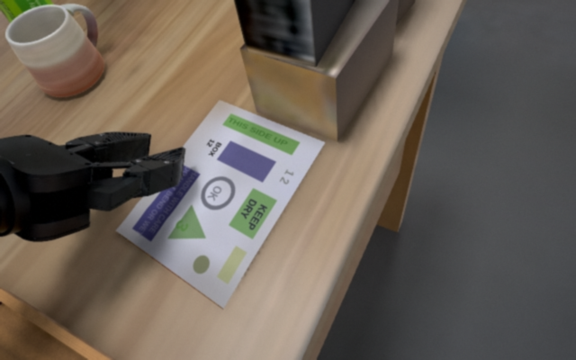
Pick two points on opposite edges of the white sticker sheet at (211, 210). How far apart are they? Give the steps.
Actual size ~ 19.3 cm
Edges: (169, 270), (275, 122)
Size in the image = sqrt((275 - 169)**2 + (270 - 122)**2) = 182 px
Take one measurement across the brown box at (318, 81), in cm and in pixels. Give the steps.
Actual size ~ 17.7 cm
Edges: (254, 106), (392, 53)
Size in the image = sqrt((392 - 254)**2 + (106 - 53)**2) = 148 px
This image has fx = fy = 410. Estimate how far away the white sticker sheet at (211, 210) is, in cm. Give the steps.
Distance = focal length * actual size / size in the image = 410 * 19.3 / 182 = 43.5 cm
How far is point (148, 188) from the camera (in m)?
0.36
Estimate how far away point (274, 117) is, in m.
0.47
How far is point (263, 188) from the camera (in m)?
0.42
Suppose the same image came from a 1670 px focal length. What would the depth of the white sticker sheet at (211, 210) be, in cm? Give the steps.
Distance = focal length * actual size / size in the image = 1670 * 19.3 / 182 = 177.1 cm
